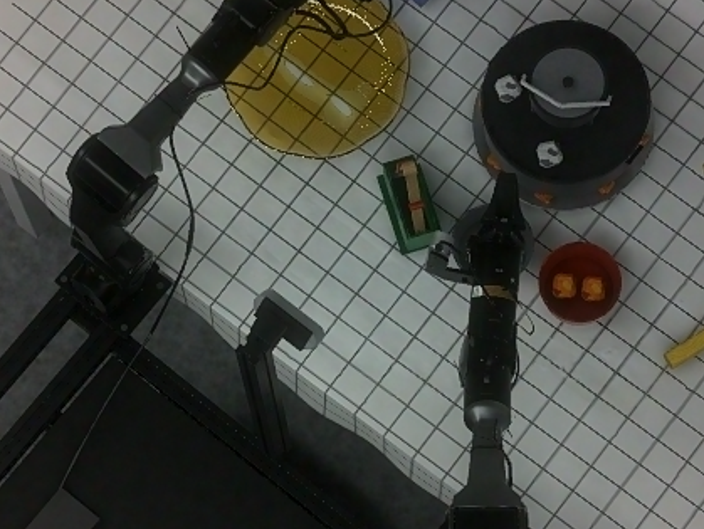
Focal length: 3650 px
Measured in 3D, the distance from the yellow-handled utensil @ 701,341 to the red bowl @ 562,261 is 0.21m.
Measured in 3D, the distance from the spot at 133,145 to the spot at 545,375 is 0.70m.
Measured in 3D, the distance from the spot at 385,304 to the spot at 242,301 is 0.19m.
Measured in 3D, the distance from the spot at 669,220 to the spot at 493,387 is 0.54m.
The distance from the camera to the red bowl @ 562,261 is 4.78m.
